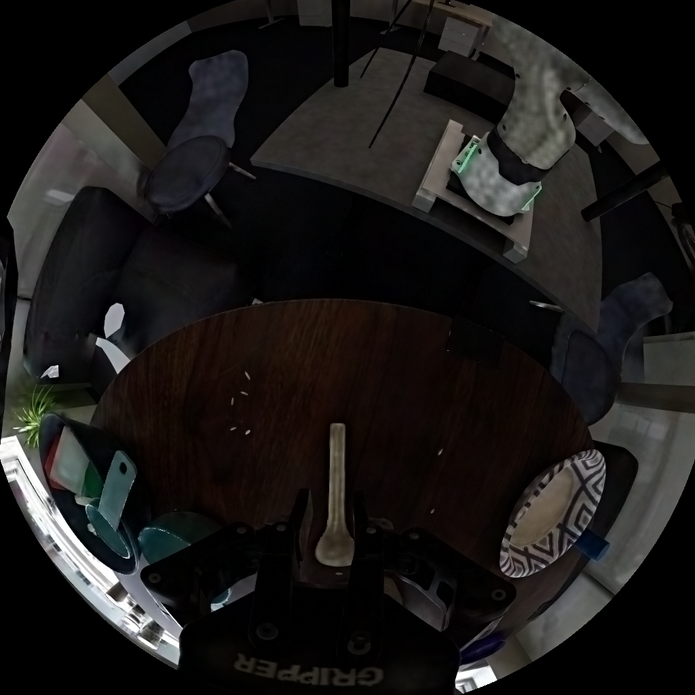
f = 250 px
Which one is less deep in the scene, the chair at (212, 101) or the surface at (331, 301)?
Answer:
surface at (331, 301)
Would you say the surface at (191, 548) or the spoon at (339, 552) is farther from the camera?
Answer:
spoon at (339, 552)
Find the real distance, not the image one, between the surface at (186, 423) and the spoon at (339, 552). I need it in millimeters. Digits only.
Answer:
172
Is the surface at (113, 464) or the surface at (186, 423) the nearer one?
Answer:
surface at (113, 464)
I'd like the distance from the camera to the surface at (111, 385). I need it in millimeters. Digits only.
Answer:
173
Checking: how far is the surface at (428, 250) from my camera right now, in millimeters? Digits only.
Answer:
1286
How far is the surface at (428, 250) located from the chair at (212, 101), in millimeters? Digits only.
Answer:
1563
How far are the surface at (331, 301) and the surface at (191, 548) from each other, in millimeters? Digits only.
Answer:
169
